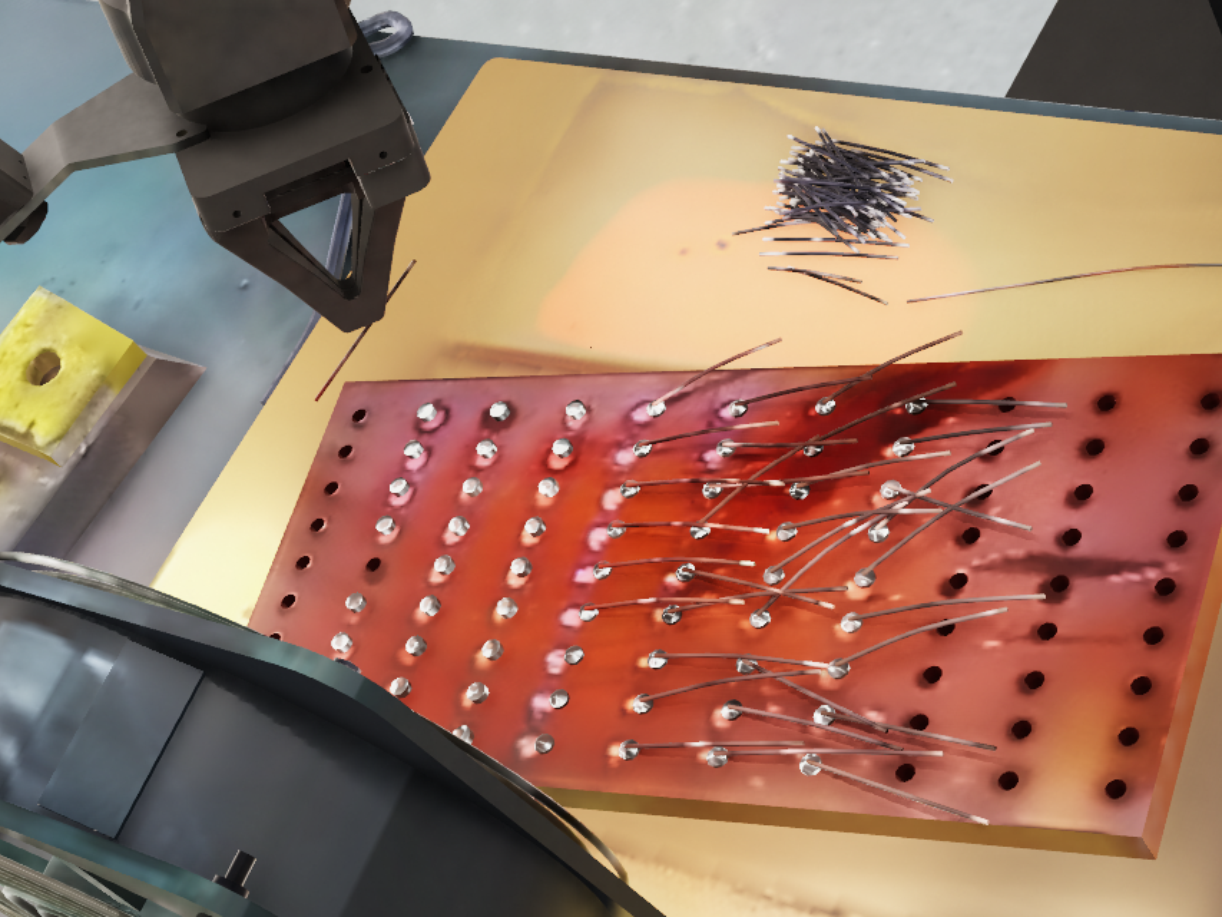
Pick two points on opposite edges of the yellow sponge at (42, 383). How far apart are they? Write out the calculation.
Actual size ≈ 6.2 cm
Edges: (0, 440), (93, 316)
Apparent size = sqrt((93 - 0)^2 + (440 - 316)^2) = 155 px
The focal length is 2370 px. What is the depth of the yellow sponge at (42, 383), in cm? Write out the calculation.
Depth = focal length * actual size / apparent size = 2370 * 6.2 / 155 = 94.8 cm
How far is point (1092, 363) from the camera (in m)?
0.686
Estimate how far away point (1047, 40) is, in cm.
159.6
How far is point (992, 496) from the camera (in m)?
0.675
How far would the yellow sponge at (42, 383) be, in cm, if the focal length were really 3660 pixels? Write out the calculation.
Depth = focal length * actual size / apparent size = 3660 * 6.2 / 155 = 146.4 cm
